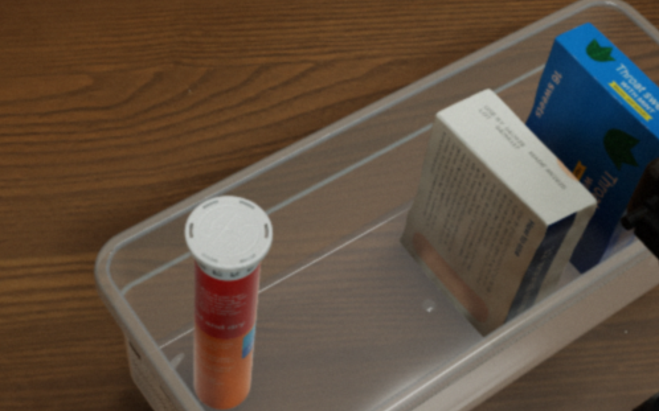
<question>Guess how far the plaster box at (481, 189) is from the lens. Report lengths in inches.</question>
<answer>roughly 22.0 inches</answer>
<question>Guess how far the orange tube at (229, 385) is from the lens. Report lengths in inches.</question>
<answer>roughly 22.1 inches</answer>
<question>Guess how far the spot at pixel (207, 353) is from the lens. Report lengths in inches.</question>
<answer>roughly 21.2 inches</answer>
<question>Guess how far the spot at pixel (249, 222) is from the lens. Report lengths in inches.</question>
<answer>roughly 19.0 inches</answer>
